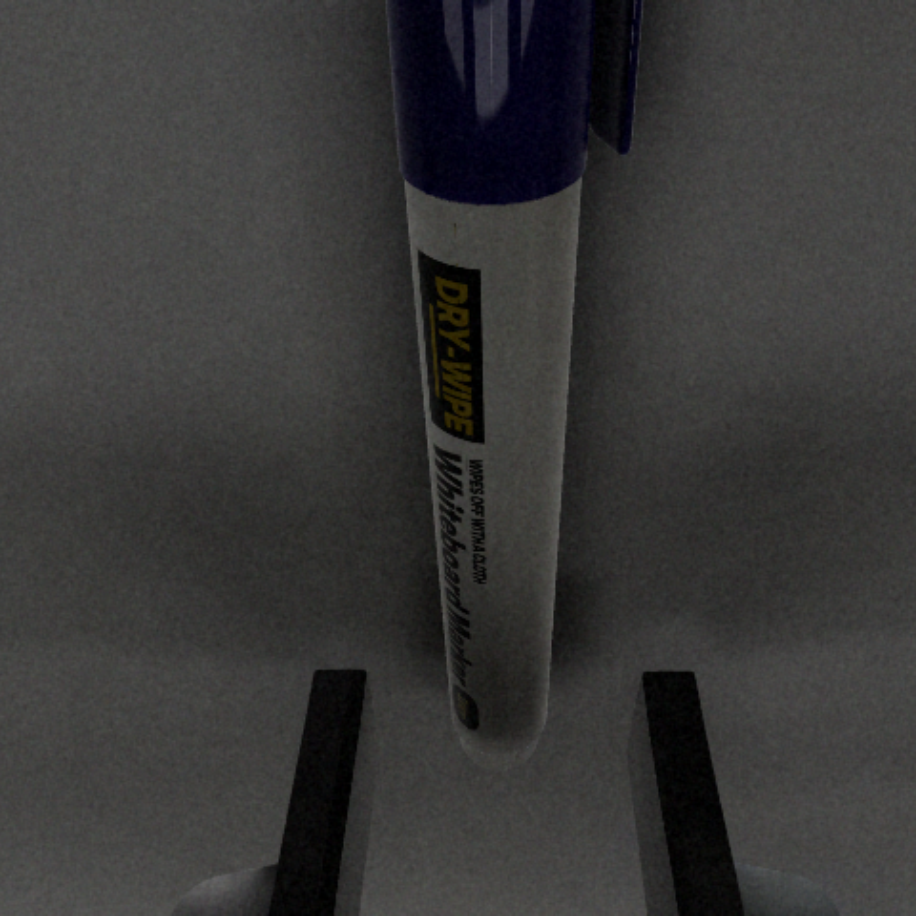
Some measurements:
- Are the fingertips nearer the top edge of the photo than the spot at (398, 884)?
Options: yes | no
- yes
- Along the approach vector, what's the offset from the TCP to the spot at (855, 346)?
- 12 millimeters
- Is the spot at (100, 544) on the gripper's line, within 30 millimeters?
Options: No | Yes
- No
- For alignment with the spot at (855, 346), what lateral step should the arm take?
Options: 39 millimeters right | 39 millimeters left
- 39 millimeters right
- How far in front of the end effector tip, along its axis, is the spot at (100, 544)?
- 11 millimeters
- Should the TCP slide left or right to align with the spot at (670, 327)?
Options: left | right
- right
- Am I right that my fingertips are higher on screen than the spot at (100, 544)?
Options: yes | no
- no
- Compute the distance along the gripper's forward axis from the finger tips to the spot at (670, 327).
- 12 millimeters
